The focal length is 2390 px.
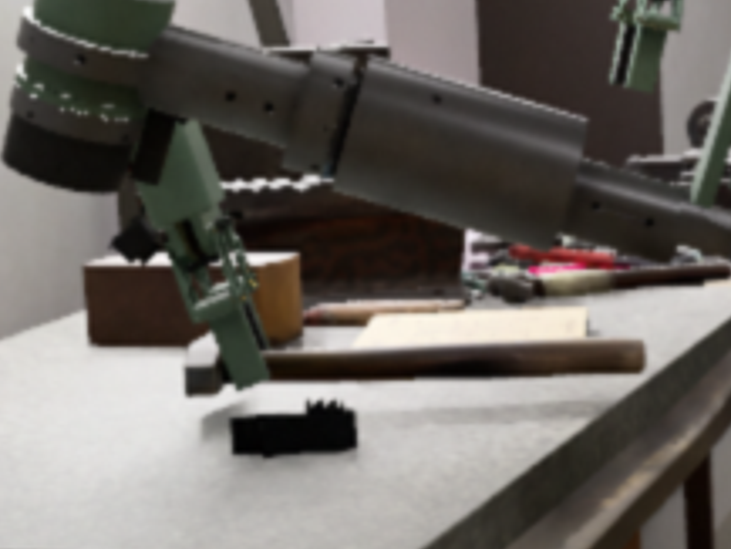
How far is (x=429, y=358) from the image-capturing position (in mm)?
1531

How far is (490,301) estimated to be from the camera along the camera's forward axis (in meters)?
2.042

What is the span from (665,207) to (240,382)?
392mm

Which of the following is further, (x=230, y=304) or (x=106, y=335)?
(x=106, y=335)

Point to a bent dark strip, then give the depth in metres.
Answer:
[274,446], 1.424 metres

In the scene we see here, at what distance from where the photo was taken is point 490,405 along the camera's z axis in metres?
1.553

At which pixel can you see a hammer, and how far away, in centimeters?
(328, 372), 154.1 centimeters

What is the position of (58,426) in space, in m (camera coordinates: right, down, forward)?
(-0.199, 0.099, 1.573)

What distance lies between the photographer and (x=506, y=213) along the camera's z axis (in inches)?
48.39

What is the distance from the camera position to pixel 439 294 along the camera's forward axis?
2037mm

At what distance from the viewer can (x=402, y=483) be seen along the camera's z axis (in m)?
1.333

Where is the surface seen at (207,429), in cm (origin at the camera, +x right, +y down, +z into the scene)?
(-10.0, 9.9, 153.0)

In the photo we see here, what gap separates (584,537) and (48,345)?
72.3cm

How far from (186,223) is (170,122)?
0.894 feet

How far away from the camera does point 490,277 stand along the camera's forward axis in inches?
80.28

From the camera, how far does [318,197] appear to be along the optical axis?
2.006m

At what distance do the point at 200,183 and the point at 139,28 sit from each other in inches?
11.47
